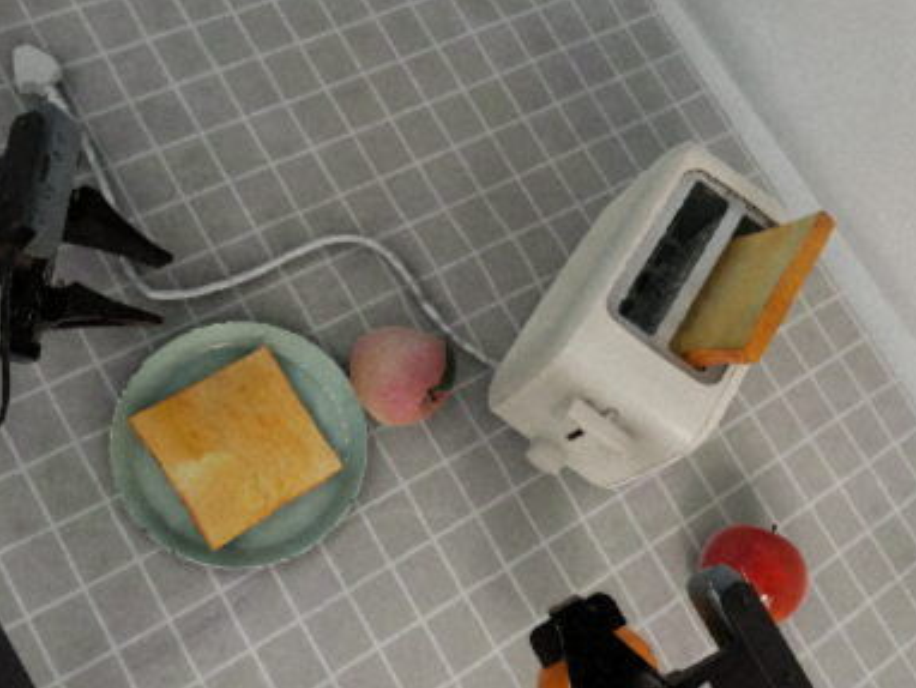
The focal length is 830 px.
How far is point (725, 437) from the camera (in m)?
0.729
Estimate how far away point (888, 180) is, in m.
0.756
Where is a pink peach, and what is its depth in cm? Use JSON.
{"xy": [418, 384], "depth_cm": 59.7}
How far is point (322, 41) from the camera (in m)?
0.733
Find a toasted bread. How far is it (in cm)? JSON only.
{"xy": [238, 435], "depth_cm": 60.7}
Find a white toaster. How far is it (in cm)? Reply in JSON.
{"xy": [598, 336], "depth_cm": 53.5}
